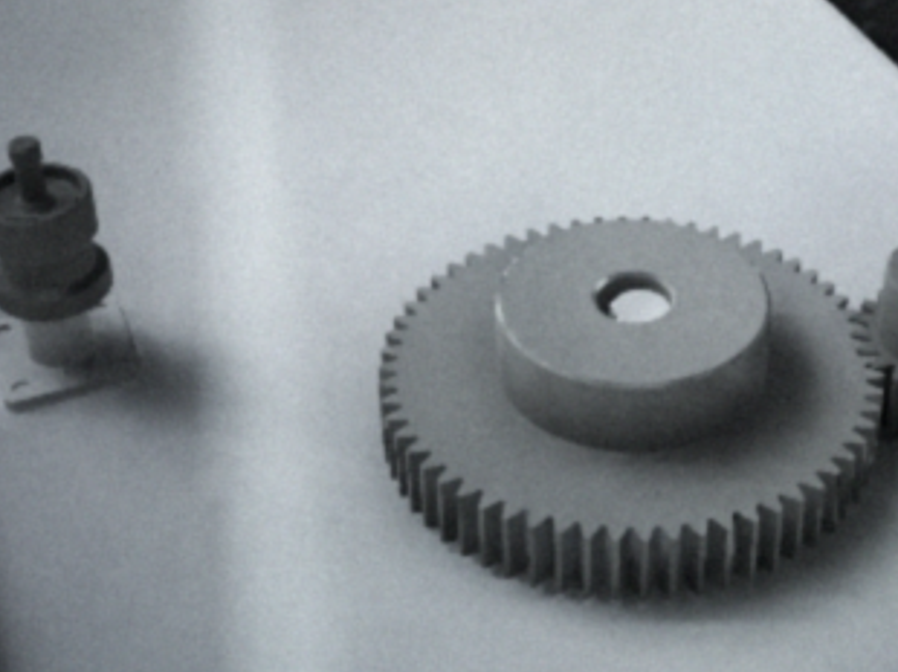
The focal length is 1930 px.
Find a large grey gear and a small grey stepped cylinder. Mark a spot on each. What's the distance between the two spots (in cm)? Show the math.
Large grey gear: at (641, 418), depth: about 22.5 cm
Small grey stepped cylinder: at (47, 279), depth: about 23.9 cm
Difference across the image: about 7.6 cm
Depth difference = 23.9 - 22.5 = 1.4 cm
Total distance = sqrt(difference across the image^2 + depth difference^2) = sqrt(7.6^2 + 1.4^2) = 7.7 cm
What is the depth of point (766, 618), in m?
0.221
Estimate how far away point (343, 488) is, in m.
0.236
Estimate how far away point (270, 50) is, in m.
0.316
